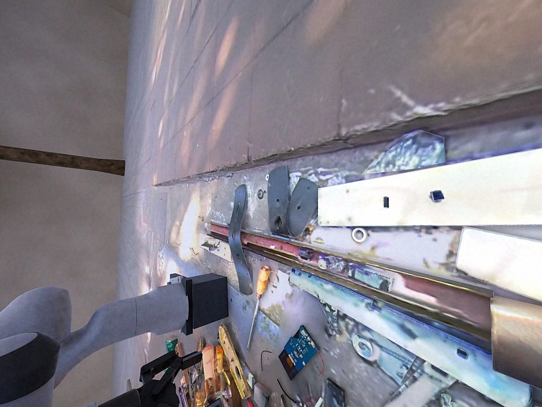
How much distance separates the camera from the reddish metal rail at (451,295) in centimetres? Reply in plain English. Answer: Maybe 27.0 centimetres.
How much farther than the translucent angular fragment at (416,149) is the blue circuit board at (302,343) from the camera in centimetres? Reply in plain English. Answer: by 15.8 centimetres
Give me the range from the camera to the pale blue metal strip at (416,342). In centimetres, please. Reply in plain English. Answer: Depth: 28.8 centimetres.
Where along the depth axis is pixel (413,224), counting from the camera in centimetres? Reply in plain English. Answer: That's 29.6 centimetres.
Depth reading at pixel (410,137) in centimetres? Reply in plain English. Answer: Its depth is about 30.8 centimetres.
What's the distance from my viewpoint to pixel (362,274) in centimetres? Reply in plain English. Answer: Depth: 34.8 centimetres.
